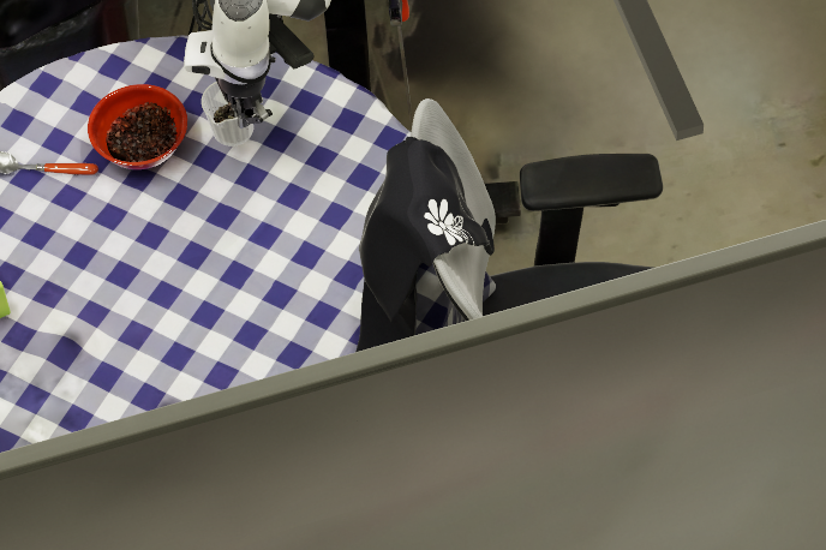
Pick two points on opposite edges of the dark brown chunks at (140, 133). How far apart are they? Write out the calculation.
True size: about 11.8 cm
Edge pixels: (106, 147), (173, 121)
Apparent size = sqrt((173 - 106)^2 + (147 - 121)^2) = 72 px
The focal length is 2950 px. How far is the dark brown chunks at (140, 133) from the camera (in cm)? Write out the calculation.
Depth = focal length * true size / apparent size = 2950 * 11.8 / 72 = 483.5 cm
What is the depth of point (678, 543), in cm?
310.4
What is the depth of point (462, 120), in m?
5.814
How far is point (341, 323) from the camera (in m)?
4.671
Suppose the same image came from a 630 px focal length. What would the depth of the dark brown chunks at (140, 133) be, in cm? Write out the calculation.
Depth = focal length * true size / apparent size = 630 * 11.8 / 72 = 103.2 cm
